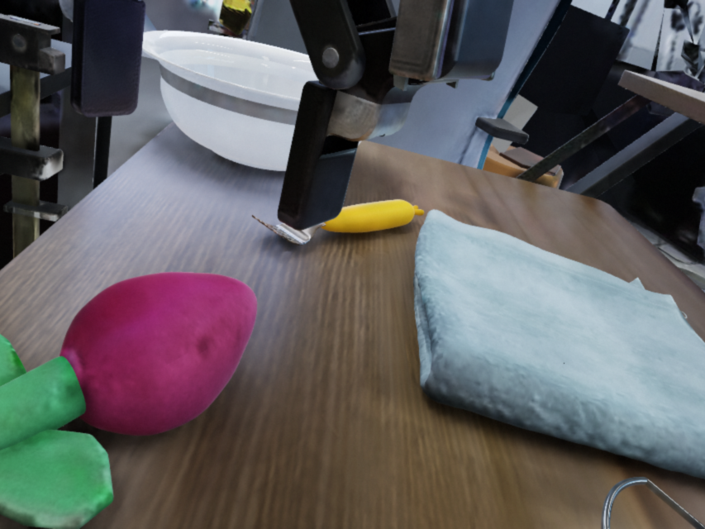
Measured from the camera, the metal pot seen at (676, 506) is 15.5cm away.
Going straight from the metal pot seen at (676, 506) to the light blue folded towel seen at (520, 349) covers 11.7cm.
By my estimate, the light blue folded towel seen at (520, 349) is 27.0cm from the camera.
In this image, the depth of the point at (359, 440) is roughly 22.7cm.
Of the point at (558, 57) and the point at (470, 145), the camera is closer to the point at (470, 145).
